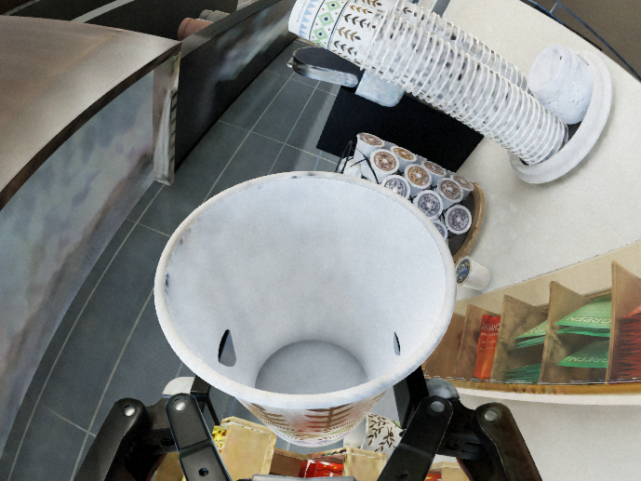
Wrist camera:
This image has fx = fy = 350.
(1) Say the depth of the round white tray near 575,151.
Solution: About 35.5 cm.
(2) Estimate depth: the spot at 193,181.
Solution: Roughly 74.9 cm from the viewpoint.
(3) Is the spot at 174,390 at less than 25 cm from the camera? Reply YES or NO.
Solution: YES.
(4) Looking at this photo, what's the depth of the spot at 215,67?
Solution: About 72.1 cm from the camera.
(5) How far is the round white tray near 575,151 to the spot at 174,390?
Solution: My estimate is 48.8 cm.
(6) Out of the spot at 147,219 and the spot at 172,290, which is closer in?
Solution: Looks like the spot at 172,290.
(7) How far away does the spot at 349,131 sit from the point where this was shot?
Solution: Close to 75.6 cm.
